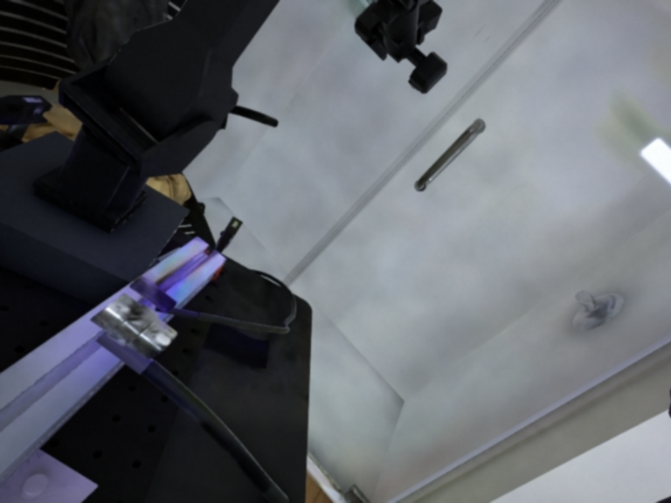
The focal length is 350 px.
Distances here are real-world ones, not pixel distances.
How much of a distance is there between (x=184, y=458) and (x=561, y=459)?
856 millimetres

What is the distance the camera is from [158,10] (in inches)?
31.62

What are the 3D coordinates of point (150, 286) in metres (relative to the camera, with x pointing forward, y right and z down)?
(0.258, -0.128, 0.025)

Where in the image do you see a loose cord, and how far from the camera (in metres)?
[257,475], 0.274 metres

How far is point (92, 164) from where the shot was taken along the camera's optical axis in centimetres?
28.9

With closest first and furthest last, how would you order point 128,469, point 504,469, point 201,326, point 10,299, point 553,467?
point 128,469 < point 10,299 < point 201,326 < point 553,467 < point 504,469

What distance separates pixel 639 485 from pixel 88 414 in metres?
1.012

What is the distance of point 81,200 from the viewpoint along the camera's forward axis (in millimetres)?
305

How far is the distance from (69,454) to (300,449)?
0.195 metres

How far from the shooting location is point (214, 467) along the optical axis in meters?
0.297

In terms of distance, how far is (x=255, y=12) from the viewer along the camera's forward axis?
27.7cm

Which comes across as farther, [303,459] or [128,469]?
[303,459]

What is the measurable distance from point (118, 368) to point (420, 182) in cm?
74.8

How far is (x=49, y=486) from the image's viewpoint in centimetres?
21.8

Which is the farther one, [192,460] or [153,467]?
[192,460]

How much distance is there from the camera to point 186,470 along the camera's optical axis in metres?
0.283

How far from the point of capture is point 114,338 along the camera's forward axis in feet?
0.705

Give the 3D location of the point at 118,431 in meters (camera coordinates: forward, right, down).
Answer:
(0.262, -0.152, 0.128)
